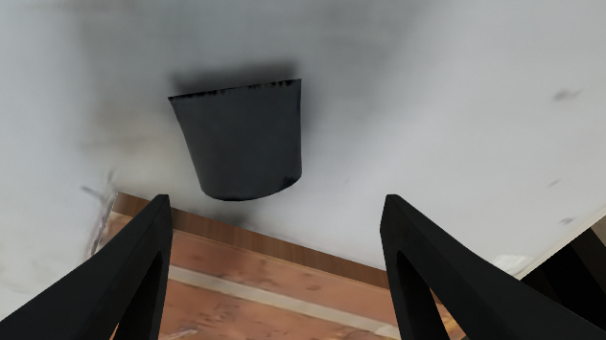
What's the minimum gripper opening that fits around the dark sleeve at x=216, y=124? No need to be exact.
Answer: 4 cm.
